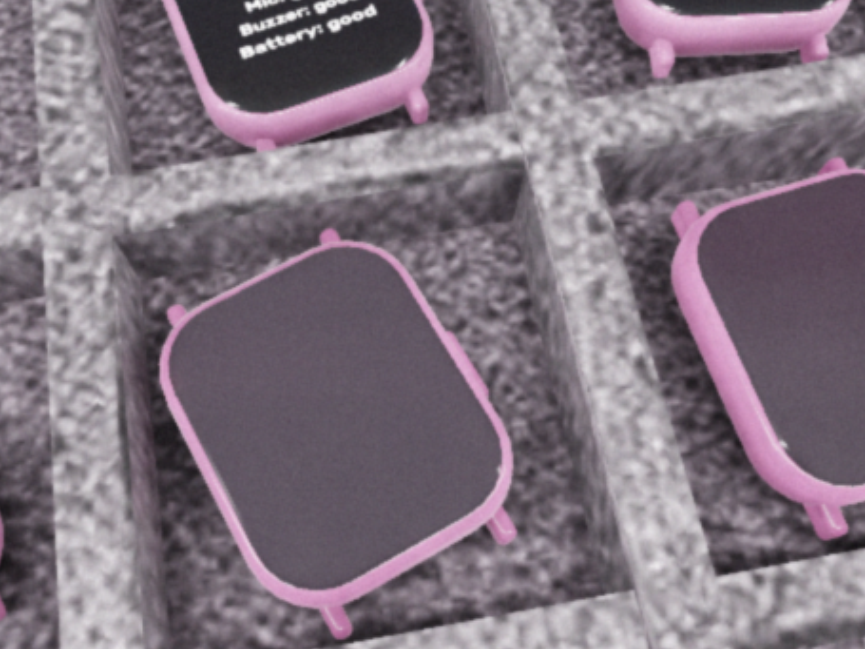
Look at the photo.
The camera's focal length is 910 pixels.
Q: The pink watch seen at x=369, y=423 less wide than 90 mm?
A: yes
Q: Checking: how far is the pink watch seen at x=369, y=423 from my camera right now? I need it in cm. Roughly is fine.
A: about 12 cm
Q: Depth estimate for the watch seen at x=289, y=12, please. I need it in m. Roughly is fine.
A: about 0.14 m
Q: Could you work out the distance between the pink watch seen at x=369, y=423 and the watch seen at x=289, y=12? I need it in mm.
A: about 67 mm
